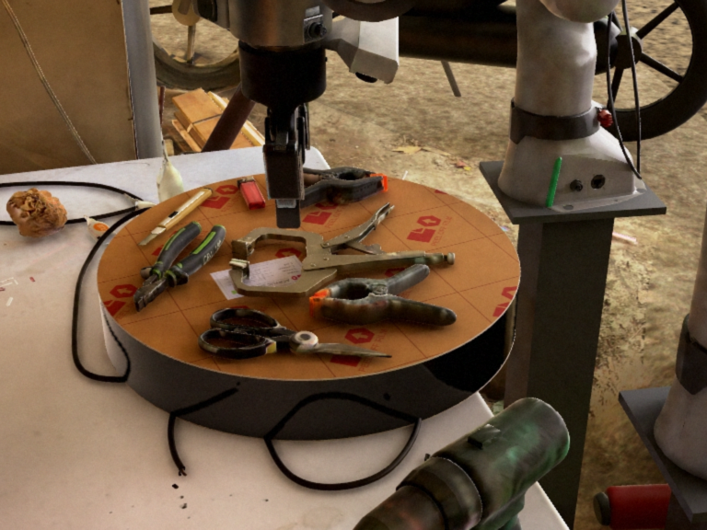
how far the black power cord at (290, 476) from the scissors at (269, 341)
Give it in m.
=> 0.14 meters.
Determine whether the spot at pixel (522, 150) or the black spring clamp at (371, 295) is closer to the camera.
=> The black spring clamp at (371, 295).
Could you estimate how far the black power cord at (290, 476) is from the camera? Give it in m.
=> 1.05 meters.
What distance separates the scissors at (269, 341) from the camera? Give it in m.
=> 1.09 meters.
